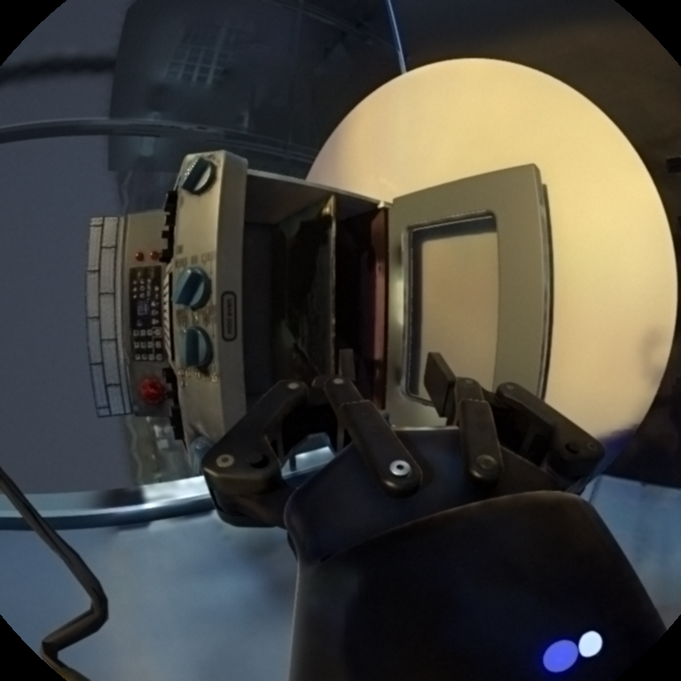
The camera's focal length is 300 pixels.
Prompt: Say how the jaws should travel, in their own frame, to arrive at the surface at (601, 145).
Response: The gripper should go 288 millimetres right, 218 millimetres up and 124 millimetres forward.

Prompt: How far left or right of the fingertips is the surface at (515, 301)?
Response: Roughly 171 millimetres right for the surface at (515, 301).

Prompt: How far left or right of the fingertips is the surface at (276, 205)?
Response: Roughly 134 millimetres left for the surface at (276, 205).

